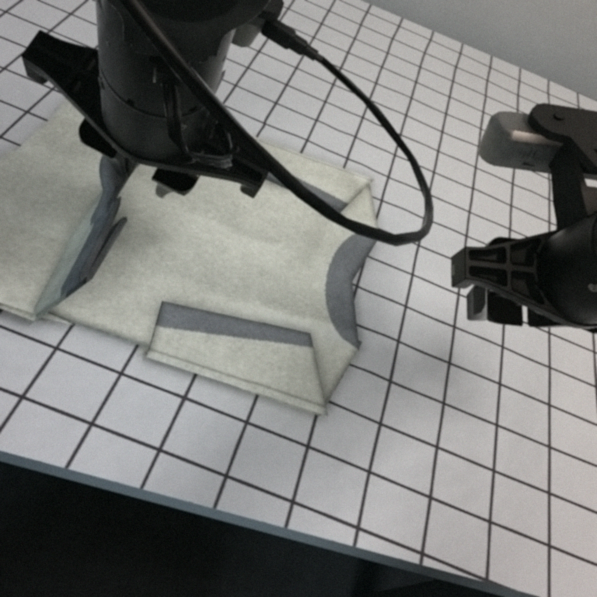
Input: what is distance of the point at (485, 586) to the camera
Tell me briefly.
Output: The z-distance from the camera to the point at (485, 586) is 374 millimetres.
Input: Depth check: is the point at (567, 50) in front of the point at (232, 502) from the camera's point of view? True or false?
Output: false
Input: Compared with the point at (88, 498), is the point at (148, 141) closer to the camera? True or false?
Output: true
Input: Estimate how far from the lens the point at (509, 407) is. Tell me briefly.
Output: Measured from the camera, the point at (509, 407) is 446 millimetres away.
Input: Camera distance of the point at (465, 458)? Tell me briefly.
Output: The point at (465, 458) appears at a camera distance of 409 millimetres.
Input: Between the point at (485, 586) and the point at (88, 498), what's the distance? Tell me briefly.
Output: The distance from the point at (485, 586) to the point at (88, 498) is 840 millimetres.
